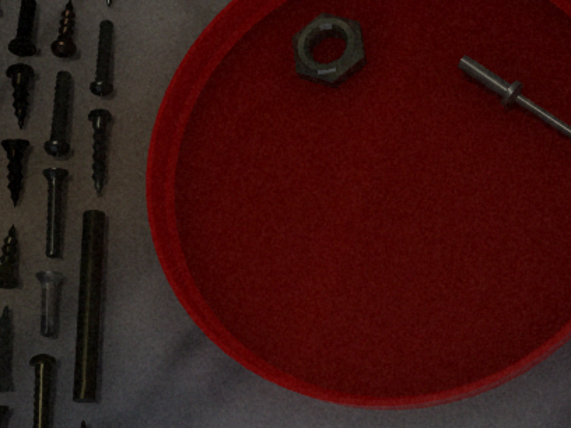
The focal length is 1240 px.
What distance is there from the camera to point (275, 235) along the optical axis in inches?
10.42

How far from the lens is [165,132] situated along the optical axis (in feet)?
0.901

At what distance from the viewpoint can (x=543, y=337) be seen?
243 millimetres

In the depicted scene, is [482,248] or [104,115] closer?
[482,248]

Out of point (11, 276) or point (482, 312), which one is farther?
point (11, 276)

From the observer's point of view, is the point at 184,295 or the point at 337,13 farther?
the point at 337,13

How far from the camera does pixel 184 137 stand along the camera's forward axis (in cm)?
27.8

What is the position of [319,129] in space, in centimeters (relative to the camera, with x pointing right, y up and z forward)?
(0.7, 1.8, 27.0)

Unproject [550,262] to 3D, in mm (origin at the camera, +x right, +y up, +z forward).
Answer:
(52, -10, 247)

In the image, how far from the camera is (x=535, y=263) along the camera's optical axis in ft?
0.813

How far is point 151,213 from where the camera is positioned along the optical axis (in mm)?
265

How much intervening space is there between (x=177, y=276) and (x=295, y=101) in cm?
4.7

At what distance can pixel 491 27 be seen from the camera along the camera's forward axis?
0.267m

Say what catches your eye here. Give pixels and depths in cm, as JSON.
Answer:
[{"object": "screw", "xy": [58, 119], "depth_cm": 28.6}]

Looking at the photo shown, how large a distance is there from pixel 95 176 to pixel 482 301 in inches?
3.59

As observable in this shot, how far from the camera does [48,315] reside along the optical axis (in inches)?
10.64
